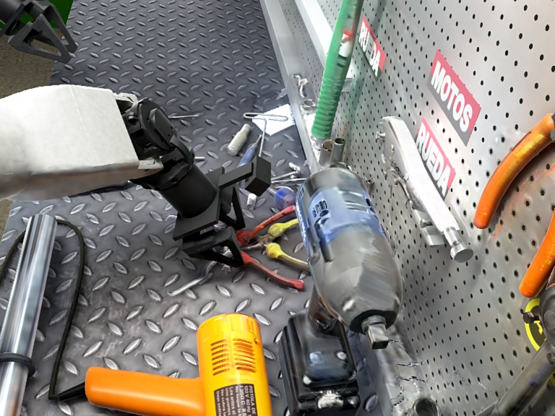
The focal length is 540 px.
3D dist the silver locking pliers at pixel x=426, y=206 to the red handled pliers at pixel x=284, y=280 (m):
0.277
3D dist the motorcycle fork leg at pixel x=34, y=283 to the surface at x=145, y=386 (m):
0.196
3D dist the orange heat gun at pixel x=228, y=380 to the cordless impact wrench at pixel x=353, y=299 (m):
0.208
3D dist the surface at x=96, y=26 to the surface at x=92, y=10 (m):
0.082
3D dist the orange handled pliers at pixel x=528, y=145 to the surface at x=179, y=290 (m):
0.481
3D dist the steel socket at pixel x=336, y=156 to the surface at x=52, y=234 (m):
0.419
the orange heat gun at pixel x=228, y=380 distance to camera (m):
0.559
